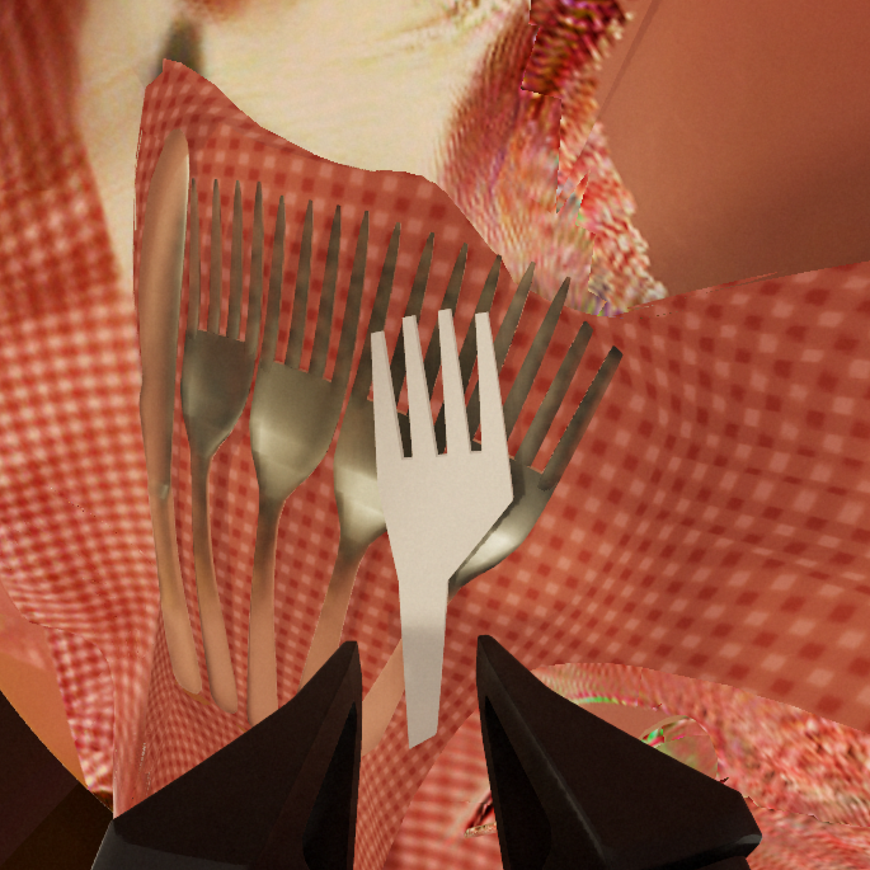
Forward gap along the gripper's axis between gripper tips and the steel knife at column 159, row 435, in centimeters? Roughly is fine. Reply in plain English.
Measured along the approach axis, the fingertips are short of the steel knife at column 159, row 435 by 4 cm.
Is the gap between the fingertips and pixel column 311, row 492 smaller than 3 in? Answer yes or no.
Yes.
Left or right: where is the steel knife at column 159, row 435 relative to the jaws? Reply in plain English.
To reach the steel knife at column 159, row 435, the hand has to go left.
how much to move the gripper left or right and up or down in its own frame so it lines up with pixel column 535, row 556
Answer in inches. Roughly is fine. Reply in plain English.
To line the gripper up with pixel column 535, row 556 in its own frame, it should move 1 in right and 1 in up.
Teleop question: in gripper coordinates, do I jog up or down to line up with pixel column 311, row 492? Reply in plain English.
In the gripper's own frame, pointing straight at pixel column 311, row 492 requires the gripper to move up.
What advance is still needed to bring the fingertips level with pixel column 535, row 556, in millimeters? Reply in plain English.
Pixel column 535, row 556 lies ahead of the gripper tips, along the gripper axis, by 5 mm.
